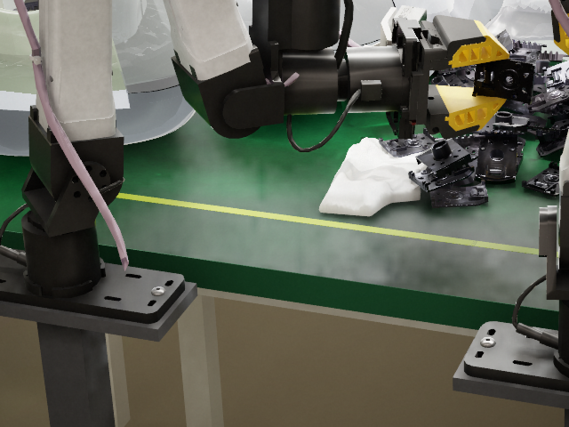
Question: For this image, determine the depth of the white cloth @ (382, 181). Report lengths in metres. Roughly is fine.
Answer: 1.7 m.

Question: What depth does the camera see the flat black plate @ (453, 179) at (metres)? Roughly is fine.
Answer: 1.7 m.

Question: Measure the white cloth @ (382, 181) to point (220, 2), straight line. Report lengths in metres. Roughly is fine.
Answer: 0.3 m.

